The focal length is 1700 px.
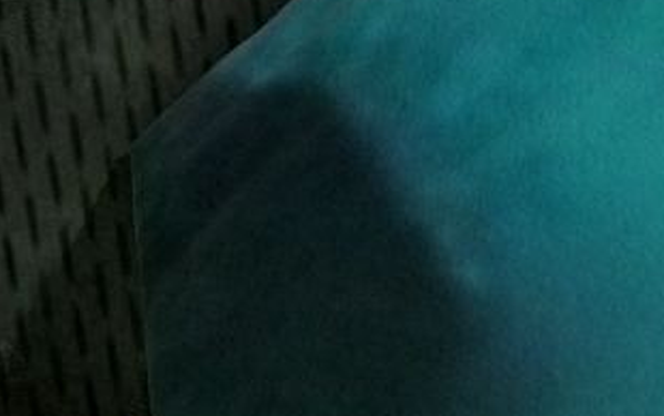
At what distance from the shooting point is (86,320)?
54.2 cm

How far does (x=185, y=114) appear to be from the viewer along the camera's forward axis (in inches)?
19.73

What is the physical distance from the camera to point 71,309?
1.778 ft

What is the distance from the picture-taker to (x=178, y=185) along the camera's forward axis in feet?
1.551

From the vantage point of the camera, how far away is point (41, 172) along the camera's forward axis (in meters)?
0.543

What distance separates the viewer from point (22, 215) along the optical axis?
543 mm

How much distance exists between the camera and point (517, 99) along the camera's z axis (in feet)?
1.290

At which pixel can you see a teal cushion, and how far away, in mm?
(632, 136), 369 mm

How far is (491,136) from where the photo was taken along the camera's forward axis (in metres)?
0.389
